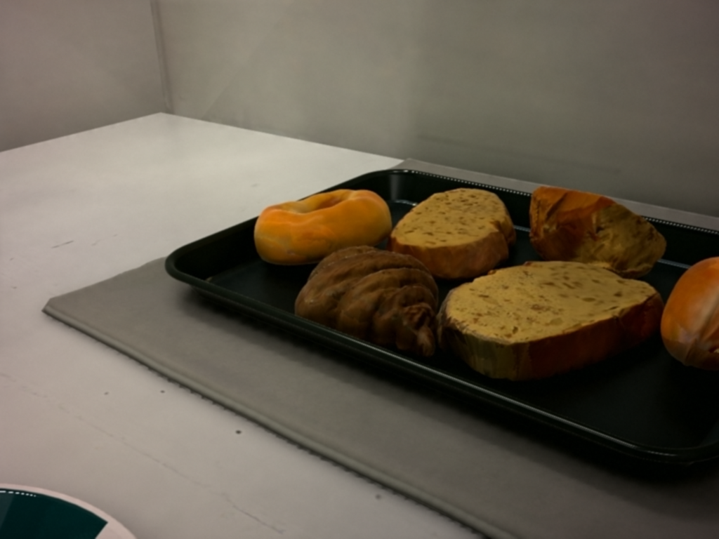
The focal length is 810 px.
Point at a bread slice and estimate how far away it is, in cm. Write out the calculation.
Position in the image: (553, 298)
Edges: (438, 344), (657, 290)
Apparent size = sqrt((657 - 438)^2 + (344 - 290)^2) = 226 px
Actual size ≈ 12.0 cm
Distance = focal length * actual size / apparent size = 810 * 12.0 / 226 = 43.0 cm
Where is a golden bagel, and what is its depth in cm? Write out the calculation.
Position in the image: (335, 229)
Edges: (254, 244), (389, 210)
Apparent size = sqrt((389 - 254)^2 + (244 - 210)^2) = 139 px
Actual size ≈ 9.0 cm
Distance = focal length * actual size / apparent size = 810 * 9.0 / 139 = 52.4 cm
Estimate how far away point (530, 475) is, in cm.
33.6
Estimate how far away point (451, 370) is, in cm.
40.8
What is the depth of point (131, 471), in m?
0.360
